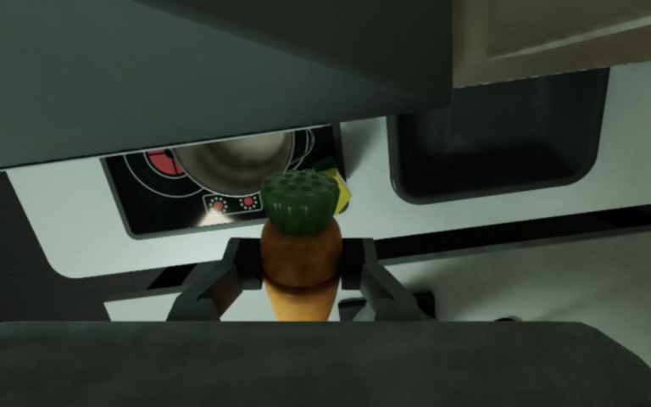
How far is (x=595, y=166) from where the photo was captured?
36.2 cm

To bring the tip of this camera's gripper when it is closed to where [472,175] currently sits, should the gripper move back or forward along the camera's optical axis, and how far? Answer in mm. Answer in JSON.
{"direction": "forward", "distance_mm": 247}

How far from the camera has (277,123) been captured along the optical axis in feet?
0.208

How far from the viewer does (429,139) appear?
1.334 feet

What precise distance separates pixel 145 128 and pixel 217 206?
31.8 centimetres

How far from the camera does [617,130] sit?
1.146 ft

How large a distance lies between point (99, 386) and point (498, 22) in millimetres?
136

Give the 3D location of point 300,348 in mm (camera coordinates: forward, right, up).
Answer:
(86, -7, -41)

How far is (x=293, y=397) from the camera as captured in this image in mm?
76

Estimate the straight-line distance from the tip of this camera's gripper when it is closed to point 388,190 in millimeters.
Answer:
241

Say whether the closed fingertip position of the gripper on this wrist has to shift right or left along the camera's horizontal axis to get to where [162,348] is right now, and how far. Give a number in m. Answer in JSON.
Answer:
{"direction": "left", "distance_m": 0.036}

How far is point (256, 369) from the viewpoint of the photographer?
0.082 metres

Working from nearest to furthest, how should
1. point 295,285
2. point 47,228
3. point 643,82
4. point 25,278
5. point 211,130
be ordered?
point 211,130 → point 295,285 → point 643,82 → point 47,228 → point 25,278

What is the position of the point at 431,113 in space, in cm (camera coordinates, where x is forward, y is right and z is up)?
(39.6, 14.0, 11.9)

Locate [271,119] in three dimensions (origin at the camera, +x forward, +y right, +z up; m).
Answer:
(0.062, -0.011, 0.017)

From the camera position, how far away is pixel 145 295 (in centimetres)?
54.0

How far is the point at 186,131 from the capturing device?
63 millimetres

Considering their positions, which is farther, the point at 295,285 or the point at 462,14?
the point at 295,285

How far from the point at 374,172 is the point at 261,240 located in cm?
25.3

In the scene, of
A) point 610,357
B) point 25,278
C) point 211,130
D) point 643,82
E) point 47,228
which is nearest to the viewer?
point 211,130

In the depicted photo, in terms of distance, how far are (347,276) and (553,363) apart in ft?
0.234

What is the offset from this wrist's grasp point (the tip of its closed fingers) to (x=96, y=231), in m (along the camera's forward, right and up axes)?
(0.230, -0.273, -0.014)

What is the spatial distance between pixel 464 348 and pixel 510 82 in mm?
410

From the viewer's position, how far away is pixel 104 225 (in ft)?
1.216

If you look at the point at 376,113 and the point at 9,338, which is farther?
the point at 9,338

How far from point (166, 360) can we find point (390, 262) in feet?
1.586
